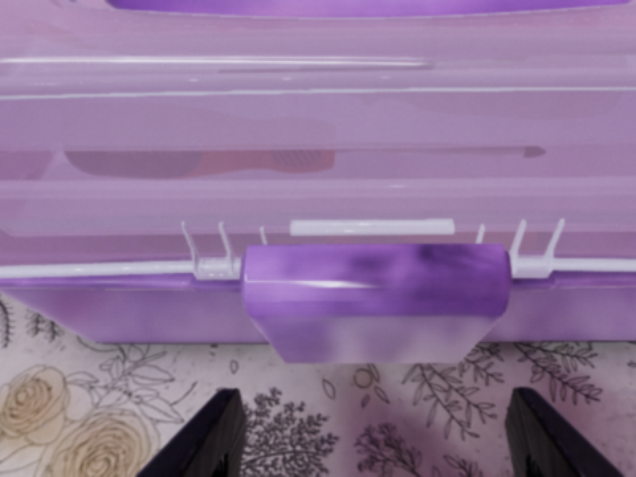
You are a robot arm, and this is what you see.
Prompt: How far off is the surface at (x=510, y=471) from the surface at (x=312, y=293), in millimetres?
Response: about 121 mm

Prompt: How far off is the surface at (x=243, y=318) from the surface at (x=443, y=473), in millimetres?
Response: about 89 mm

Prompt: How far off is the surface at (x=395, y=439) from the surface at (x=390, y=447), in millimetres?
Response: about 3 mm

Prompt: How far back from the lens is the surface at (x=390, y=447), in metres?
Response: about 0.148 m

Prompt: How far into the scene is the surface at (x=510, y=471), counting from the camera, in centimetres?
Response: about 13.9 cm

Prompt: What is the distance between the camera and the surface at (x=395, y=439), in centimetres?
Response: about 14.9 cm

